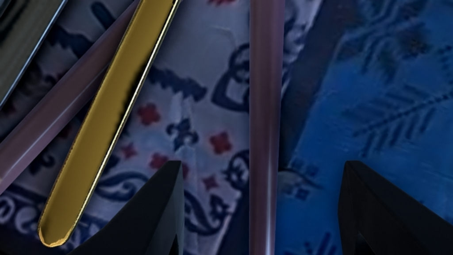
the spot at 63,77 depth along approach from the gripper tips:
2 cm
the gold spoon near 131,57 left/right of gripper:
left
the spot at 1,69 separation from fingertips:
6 cm
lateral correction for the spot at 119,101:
left
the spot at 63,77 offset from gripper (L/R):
4 cm left
